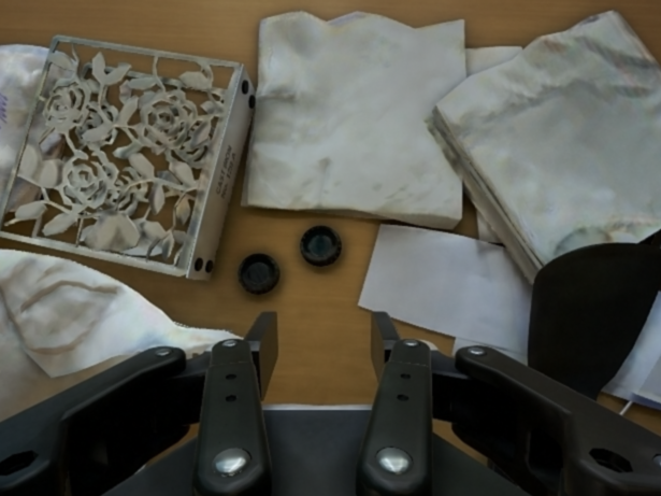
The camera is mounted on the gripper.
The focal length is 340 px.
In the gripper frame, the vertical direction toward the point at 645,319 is down.
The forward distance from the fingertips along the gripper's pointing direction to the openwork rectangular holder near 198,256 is 3.4 in.
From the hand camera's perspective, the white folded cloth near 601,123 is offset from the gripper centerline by 4.6 in up.
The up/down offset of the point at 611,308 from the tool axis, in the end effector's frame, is 0.4 in down.
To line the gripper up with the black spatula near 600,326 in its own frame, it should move 7.3 in to the right and 0.9 in down.
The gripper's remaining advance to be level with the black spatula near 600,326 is 2.9 in.
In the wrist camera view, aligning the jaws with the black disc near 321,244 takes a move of 0.2 in to the left and 1.1 in up.
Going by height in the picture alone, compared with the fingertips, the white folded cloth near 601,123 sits higher.
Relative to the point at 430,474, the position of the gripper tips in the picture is higher.
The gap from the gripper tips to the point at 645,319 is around 8.9 in.
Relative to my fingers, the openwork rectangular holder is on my left.
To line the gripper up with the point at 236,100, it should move 2.5 in to the left and 5.2 in up.
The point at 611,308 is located 8.0 in from the end effector's fingertips.
